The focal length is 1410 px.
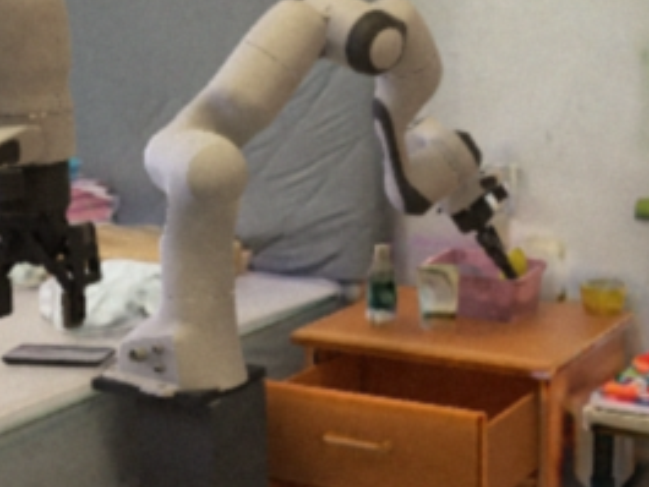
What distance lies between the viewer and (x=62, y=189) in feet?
4.54

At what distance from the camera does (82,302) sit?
139.4 cm

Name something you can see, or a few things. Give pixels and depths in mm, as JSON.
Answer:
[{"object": "cup", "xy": [437, 302], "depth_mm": 2552}, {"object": "small bottle", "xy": [385, 314], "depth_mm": 2586}, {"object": "black phone", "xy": [23, 358], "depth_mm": 2348}]

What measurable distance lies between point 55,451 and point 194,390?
0.23m

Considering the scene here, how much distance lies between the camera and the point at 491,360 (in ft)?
7.83

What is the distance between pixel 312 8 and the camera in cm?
214.9

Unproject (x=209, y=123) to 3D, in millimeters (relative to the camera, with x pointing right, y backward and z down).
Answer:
(-172, -2162, -182)

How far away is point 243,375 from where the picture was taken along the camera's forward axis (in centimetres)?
220.1

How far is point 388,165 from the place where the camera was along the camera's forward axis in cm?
245.3

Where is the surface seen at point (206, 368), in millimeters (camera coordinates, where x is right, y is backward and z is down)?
(-173, -2155, 186)

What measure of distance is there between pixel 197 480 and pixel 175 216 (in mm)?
402

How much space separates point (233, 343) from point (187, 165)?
0.31m

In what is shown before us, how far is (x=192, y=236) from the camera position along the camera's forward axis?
211.1 cm

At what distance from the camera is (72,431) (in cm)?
221.7
